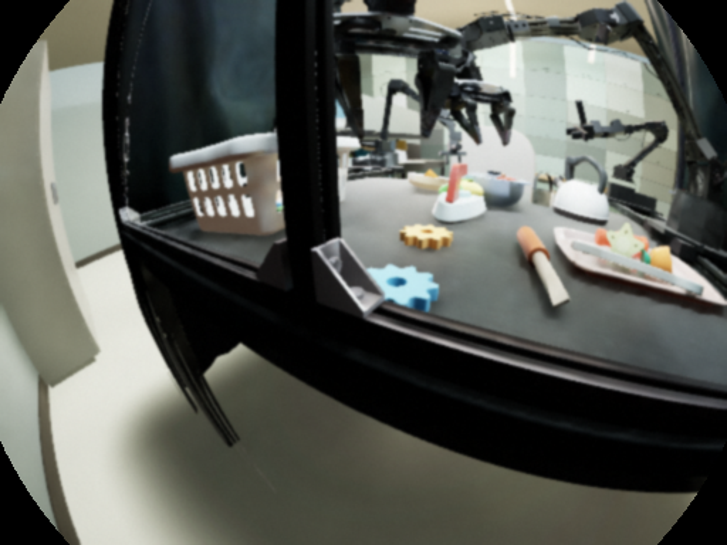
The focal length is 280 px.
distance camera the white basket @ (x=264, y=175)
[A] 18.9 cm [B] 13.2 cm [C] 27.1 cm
[C]
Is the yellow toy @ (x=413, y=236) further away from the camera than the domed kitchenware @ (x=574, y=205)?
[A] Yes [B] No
[B]
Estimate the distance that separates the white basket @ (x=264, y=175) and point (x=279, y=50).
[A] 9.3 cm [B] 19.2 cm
[B]
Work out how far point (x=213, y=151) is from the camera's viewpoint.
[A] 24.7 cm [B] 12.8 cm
[A]
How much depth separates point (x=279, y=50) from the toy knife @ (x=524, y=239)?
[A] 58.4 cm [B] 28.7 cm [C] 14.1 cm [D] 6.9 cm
[C]
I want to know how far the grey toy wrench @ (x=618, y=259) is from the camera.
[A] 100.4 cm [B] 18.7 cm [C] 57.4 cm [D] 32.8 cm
[B]
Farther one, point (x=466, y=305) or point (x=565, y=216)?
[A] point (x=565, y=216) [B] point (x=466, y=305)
[A]
